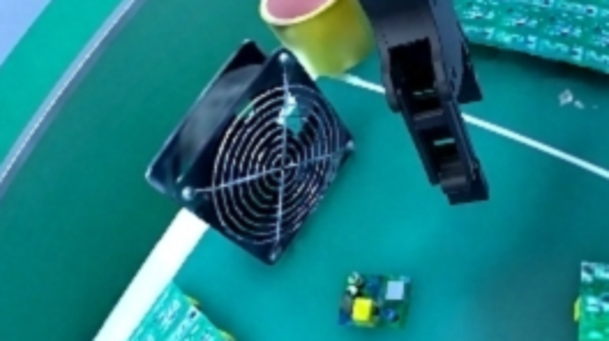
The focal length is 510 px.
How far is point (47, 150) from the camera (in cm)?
68.6
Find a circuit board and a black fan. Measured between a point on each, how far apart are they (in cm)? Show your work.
Circuit board: pixel (363, 307), depth ≈ 32.0 cm
Black fan: pixel (208, 173), depth ≈ 30.7 cm
Offset across the image ≈ 12.6 cm
Depth offset = 32.0 − 30.7 = 1.3 cm
Distance = √(offset across the image² + depth offset²) = √(12.6² + 1.3²) = 12.7 cm
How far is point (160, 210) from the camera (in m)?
0.500
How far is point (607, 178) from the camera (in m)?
0.285
